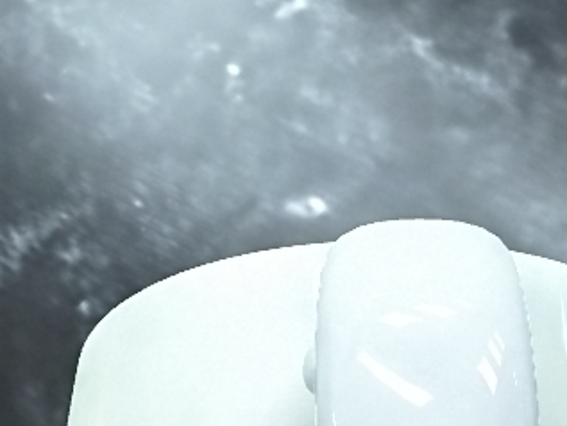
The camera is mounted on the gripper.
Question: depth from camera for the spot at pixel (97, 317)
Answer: 0.300 m.

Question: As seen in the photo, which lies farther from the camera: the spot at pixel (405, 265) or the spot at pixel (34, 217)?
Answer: The spot at pixel (34, 217).

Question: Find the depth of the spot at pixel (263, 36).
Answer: 0.322 m.

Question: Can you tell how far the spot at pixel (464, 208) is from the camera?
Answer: 0.306 m.

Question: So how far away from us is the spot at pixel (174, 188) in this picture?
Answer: 0.310 m.

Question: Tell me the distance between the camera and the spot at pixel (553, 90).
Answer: 0.315 m.

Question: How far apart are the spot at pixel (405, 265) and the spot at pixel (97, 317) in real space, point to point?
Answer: 0.153 m.

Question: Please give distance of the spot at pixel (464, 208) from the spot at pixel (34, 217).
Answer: 0.079 m.

